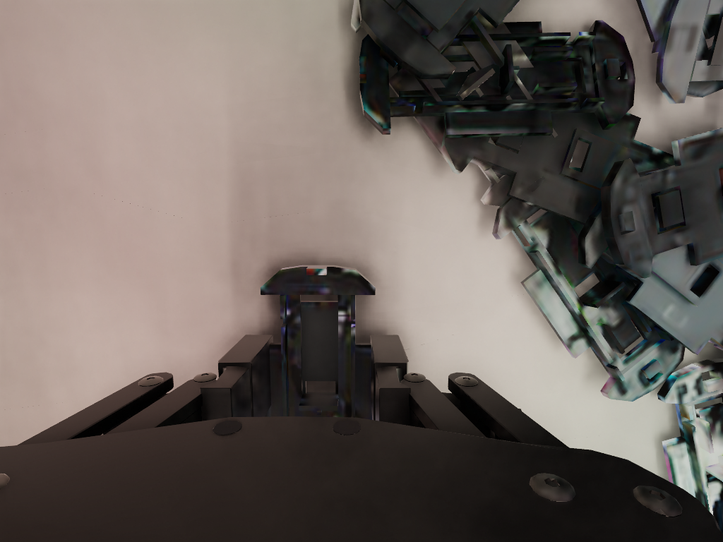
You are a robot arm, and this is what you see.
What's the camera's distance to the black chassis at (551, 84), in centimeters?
It's about 9.7 cm away.
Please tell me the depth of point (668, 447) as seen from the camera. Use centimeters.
I'd estimate 11.8 cm.
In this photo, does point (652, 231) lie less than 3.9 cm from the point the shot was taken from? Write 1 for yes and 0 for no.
0
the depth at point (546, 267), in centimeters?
Estimated at 10.5 cm.
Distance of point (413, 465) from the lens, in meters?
The camera is 0.048 m from point (413, 465).
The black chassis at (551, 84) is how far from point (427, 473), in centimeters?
roughly 9.1 cm
